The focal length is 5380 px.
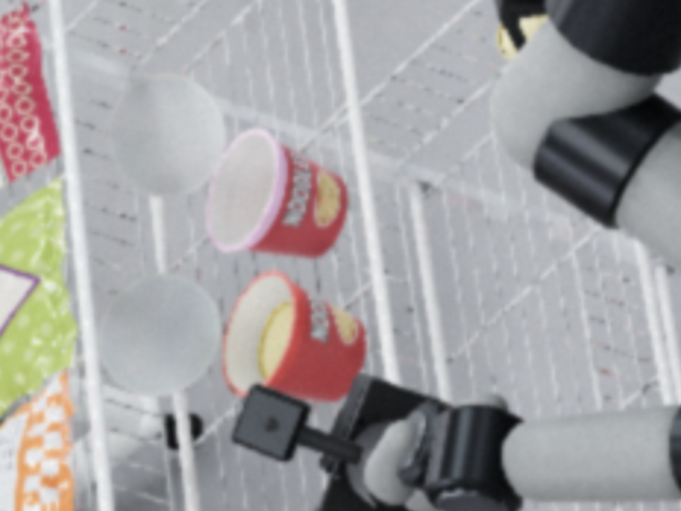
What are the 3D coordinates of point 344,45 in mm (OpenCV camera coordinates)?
(3, -157, 4018)

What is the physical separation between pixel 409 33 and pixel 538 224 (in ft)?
2.251

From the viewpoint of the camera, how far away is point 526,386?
4780mm

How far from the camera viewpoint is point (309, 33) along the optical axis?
5.266 metres

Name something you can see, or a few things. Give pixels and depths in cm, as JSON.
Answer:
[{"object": "red container", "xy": [336, 348], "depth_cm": 387.0}]

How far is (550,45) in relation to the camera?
3314 millimetres

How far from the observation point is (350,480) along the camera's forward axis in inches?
141.53

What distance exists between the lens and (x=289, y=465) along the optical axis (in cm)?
507.5

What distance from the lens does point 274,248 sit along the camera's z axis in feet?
12.962

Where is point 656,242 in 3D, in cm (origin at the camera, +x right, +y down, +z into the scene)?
(19.5, -0.8, 331.9)

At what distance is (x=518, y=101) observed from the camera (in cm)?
333.3

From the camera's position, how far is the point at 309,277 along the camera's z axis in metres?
5.139
